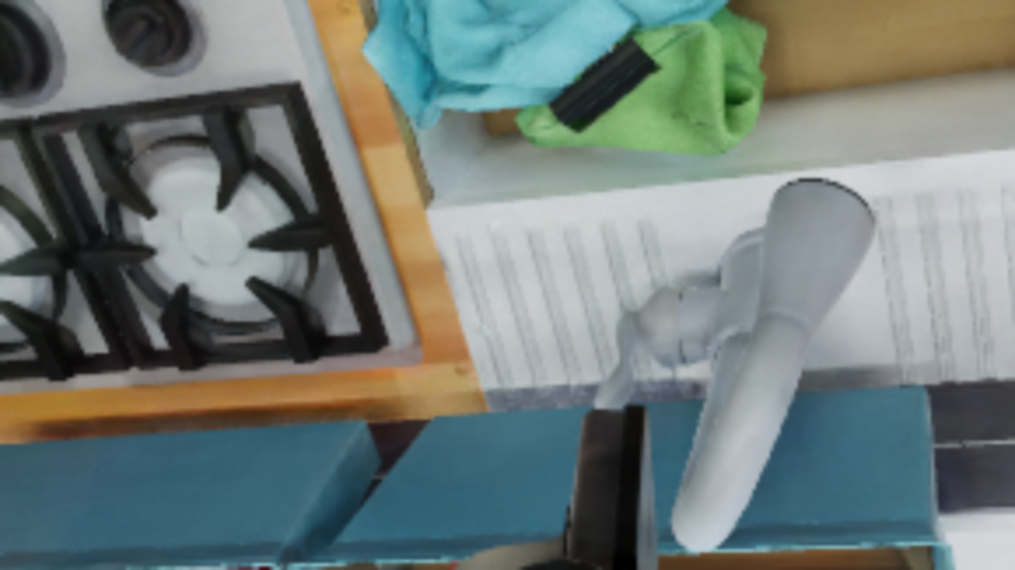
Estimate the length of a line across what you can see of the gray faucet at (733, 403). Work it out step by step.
True size ≈ 12.7 cm
Endpoints: (673, 530), (839, 183)
Size in the image = sqrt((839 - 673)^2 + (530 - 183)^2) = 385 px
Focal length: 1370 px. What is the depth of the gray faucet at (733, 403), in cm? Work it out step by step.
Depth = focal length * true size / size in the image = 1370 * 12.7 / 385 = 45.2 cm
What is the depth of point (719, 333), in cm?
56.5
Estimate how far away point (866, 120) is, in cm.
64.9
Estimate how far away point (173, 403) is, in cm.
73.9
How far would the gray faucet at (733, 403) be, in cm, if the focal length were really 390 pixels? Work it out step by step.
Depth = focal length * true size / size in the image = 390 * 12.7 / 385 = 12.9 cm
